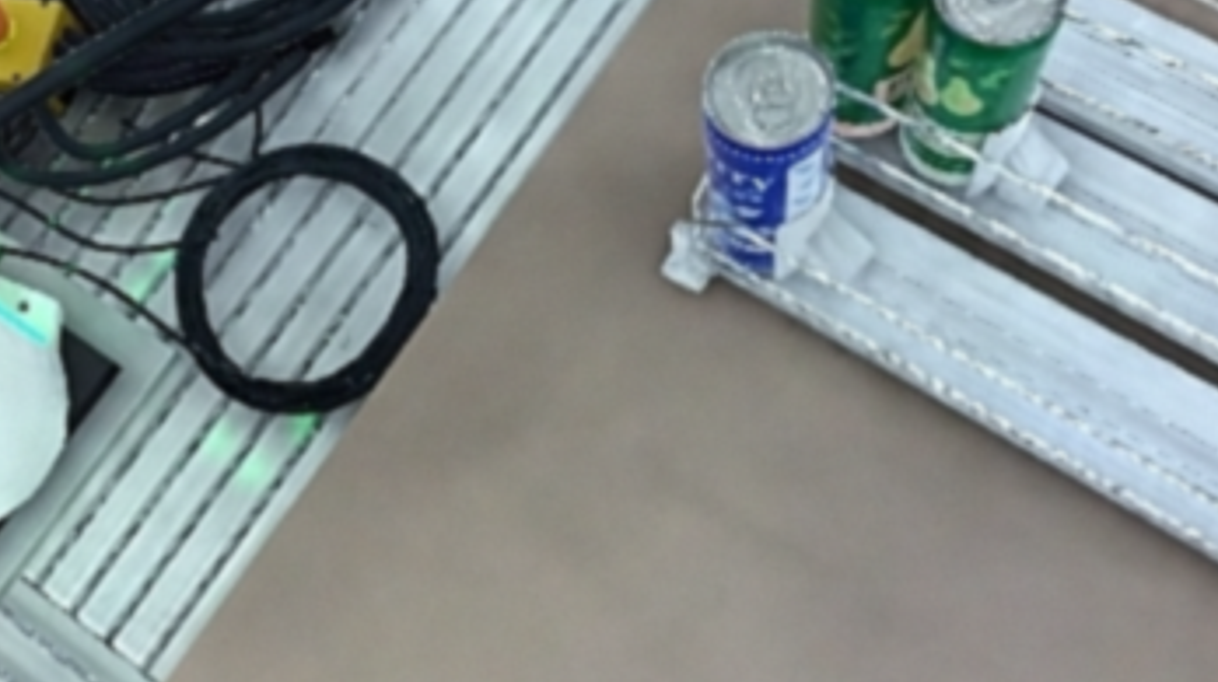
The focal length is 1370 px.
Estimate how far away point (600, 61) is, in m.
0.872
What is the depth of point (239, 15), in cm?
86.2
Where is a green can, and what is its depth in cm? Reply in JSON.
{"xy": [999, 40], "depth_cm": 52.4}
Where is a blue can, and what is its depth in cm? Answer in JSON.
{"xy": [754, 85], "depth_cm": 53.9}
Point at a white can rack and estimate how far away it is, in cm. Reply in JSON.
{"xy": [866, 257], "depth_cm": 63.6}
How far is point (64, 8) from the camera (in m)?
0.906
